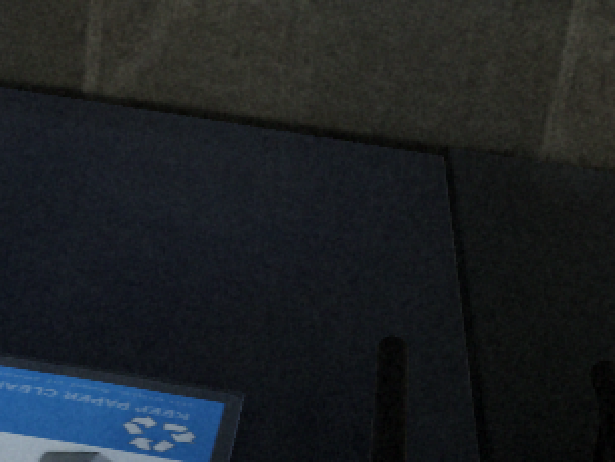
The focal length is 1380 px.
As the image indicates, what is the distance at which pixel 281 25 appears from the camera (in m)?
0.914

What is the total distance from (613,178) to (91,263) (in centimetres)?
40.1

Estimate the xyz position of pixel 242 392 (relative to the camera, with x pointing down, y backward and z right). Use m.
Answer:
(0.062, -0.529, -0.025)

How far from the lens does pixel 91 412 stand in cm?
48.8

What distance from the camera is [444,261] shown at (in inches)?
27.57

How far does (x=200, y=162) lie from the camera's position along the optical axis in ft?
2.622

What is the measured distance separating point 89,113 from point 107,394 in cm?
38.5

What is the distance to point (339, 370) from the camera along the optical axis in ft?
1.837

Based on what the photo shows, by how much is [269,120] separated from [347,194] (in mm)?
171

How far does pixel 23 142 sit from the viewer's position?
2.581 ft

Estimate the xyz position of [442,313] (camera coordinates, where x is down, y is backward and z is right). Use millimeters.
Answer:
(38, -633, 62)

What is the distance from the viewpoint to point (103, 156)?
78.4cm

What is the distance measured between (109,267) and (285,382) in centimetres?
12.6

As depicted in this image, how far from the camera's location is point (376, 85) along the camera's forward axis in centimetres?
92.4

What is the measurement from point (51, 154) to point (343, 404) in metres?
0.307

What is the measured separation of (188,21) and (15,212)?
27.8cm

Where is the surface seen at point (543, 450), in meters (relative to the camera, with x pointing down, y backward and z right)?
(0.083, -0.515, 0.089)

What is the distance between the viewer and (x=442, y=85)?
0.921m
